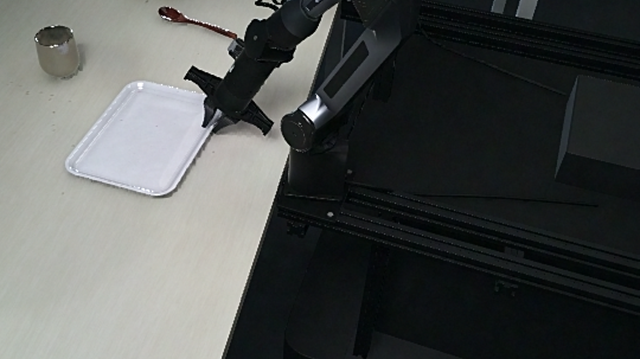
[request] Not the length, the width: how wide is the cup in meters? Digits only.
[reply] 0.07
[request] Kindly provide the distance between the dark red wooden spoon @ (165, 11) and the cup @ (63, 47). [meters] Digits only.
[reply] 0.28
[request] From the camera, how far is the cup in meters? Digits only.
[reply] 1.33
